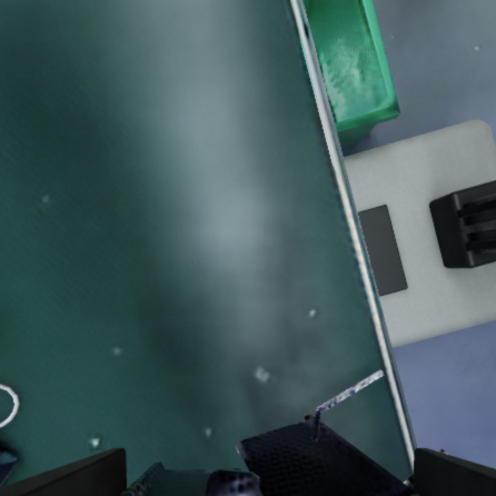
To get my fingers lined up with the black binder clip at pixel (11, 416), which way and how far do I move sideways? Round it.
11 cm to the left
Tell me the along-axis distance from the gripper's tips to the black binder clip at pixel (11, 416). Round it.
6 cm
